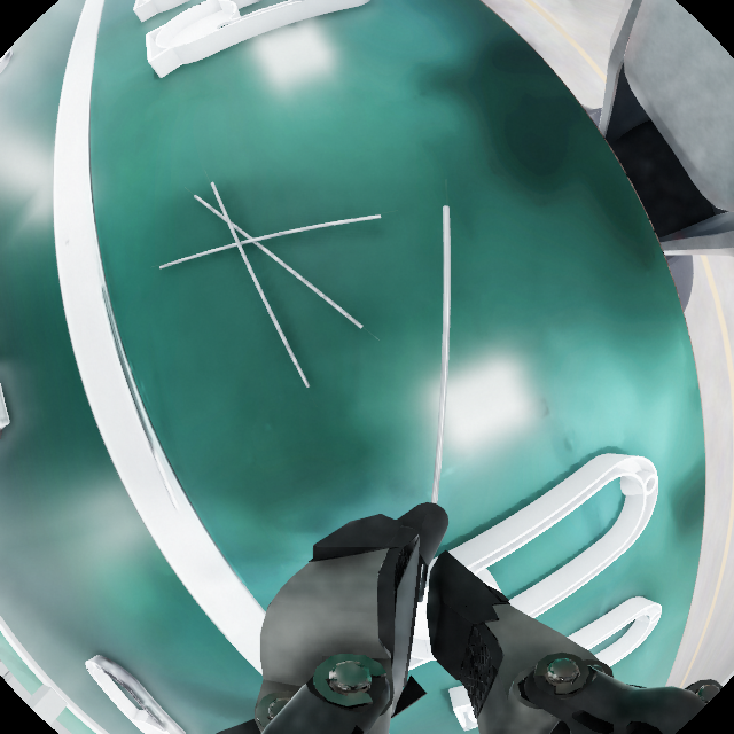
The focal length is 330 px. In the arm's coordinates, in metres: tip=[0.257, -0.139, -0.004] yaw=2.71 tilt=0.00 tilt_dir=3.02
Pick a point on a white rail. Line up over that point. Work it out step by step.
White rail: at (179, 536)
Spot straight below the gripper: (402, 498)
Offset right in the picture: about -0.112 m
Offset up in the picture: about -0.029 m
Picture right, in the arm's axes = (cos(yaw), sin(yaw)) = (cos(2.71), sin(2.71)) = (-0.908, 0.418)
Picture up, in the arm's axes = (-sin(yaw), cos(yaw)) = (-0.418, -0.908)
Move = offset right * picture right + offset up * picture up = -0.112 * (-0.908, 0.418) + (-0.029) * (-0.418, -0.908) = (0.114, -0.020) m
New position = tip + move = (0.257, -0.139) + (0.114, -0.020) = (0.371, -0.159) m
Distance to move = sqrt(0.114^2 + (-0.020)^2) = 0.116 m
Already lined up (within 0.02 m)? 0.116 >= 0.02, so no
